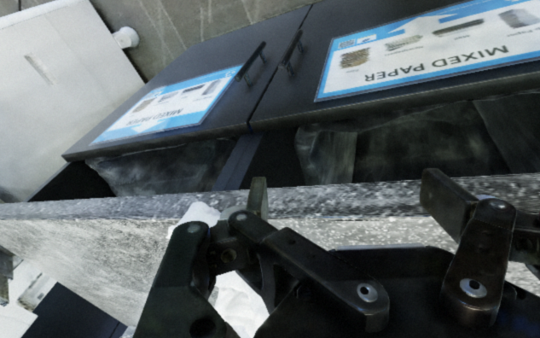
the mixed paper cabinet door at pixel (215,86) camera depth: 55 cm.
point (231,69) vs point (136,209) closest: Point (136,209).
true distance point (231,69) to point (468,288): 60 cm.
